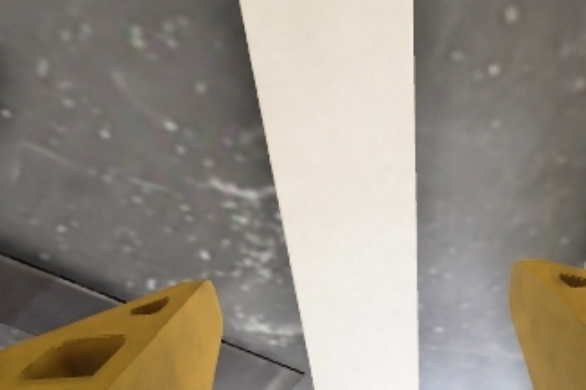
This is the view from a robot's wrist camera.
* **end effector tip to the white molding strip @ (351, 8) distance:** 6.3 cm.
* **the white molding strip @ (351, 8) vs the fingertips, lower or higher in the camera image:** Higher.
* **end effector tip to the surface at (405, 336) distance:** 7.6 cm.
